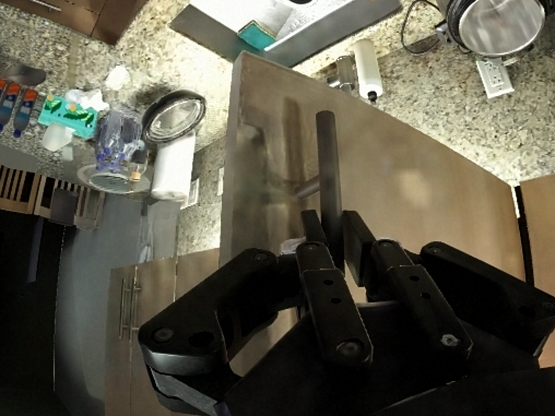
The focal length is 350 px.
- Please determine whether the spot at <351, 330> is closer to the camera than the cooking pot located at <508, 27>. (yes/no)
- yes
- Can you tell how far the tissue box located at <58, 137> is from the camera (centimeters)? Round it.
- 110 centimeters
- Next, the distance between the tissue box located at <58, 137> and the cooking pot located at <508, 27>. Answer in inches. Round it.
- 57 inches
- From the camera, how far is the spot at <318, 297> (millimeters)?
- 90 millimeters
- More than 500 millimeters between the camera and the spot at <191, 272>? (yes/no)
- yes
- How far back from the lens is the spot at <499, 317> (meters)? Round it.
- 0.09 meters
